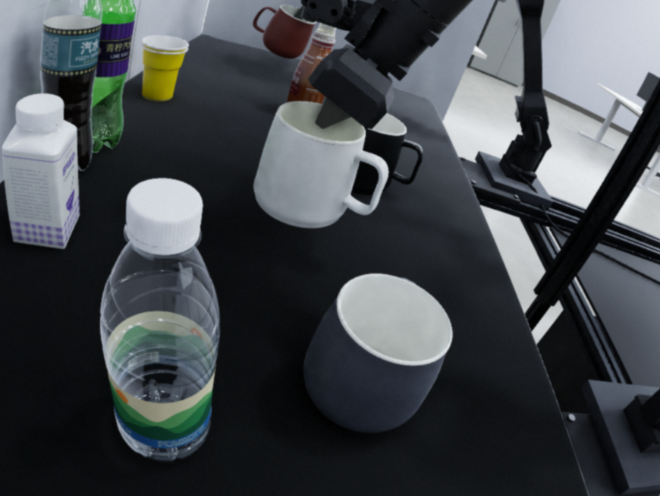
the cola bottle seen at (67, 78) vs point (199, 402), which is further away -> cola bottle seen at (67, 78)
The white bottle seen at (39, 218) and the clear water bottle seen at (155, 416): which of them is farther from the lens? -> white bottle
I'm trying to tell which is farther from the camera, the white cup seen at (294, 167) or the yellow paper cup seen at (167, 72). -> yellow paper cup
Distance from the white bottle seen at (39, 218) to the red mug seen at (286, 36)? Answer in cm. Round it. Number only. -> 62
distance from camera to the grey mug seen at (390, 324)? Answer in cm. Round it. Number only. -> 35
